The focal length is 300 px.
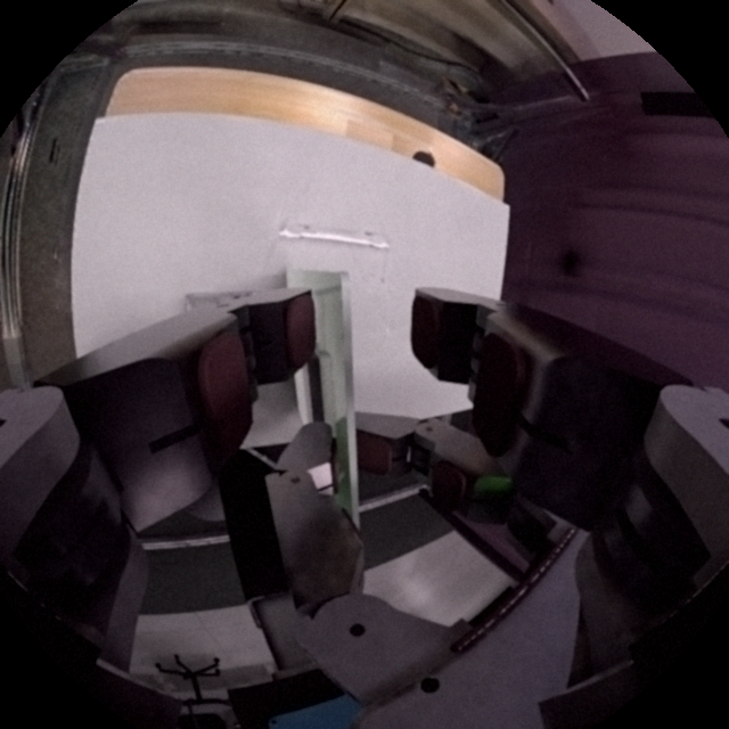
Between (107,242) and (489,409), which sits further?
(107,242)

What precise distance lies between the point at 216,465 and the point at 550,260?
161.4 cm

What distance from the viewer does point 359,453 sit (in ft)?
0.610

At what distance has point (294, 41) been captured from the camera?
64.7 cm

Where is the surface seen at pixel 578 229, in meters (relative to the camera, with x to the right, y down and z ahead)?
(0.997, -0.630, 1.026)

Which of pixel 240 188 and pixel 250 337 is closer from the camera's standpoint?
pixel 250 337

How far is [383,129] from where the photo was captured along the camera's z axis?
1.314 ft

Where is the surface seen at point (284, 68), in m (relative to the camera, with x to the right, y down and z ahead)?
(-0.306, -1.128, 0.692)

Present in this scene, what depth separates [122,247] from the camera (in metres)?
0.267

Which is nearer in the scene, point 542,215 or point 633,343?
point 633,343

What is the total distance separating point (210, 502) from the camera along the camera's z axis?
0.810 meters

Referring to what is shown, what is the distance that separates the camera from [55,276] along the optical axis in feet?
1.836

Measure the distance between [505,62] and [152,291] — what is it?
1738 mm

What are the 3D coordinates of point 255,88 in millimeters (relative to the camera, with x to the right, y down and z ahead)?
(-163, -414, 283)

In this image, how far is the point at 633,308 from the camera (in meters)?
0.875

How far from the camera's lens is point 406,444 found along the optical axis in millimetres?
178

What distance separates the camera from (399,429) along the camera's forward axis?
0.592ft

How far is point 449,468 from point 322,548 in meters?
0.079

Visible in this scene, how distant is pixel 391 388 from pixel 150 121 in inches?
23.37

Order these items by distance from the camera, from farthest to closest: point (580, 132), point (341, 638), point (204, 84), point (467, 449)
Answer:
point (580, 132) > point (204, 84) > point (467, 449) > point (341, 638)

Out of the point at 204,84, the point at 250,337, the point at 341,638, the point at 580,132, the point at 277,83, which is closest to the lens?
the point at 341,638

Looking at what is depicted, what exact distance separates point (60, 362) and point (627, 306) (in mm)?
2223

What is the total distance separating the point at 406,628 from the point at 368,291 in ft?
1.464
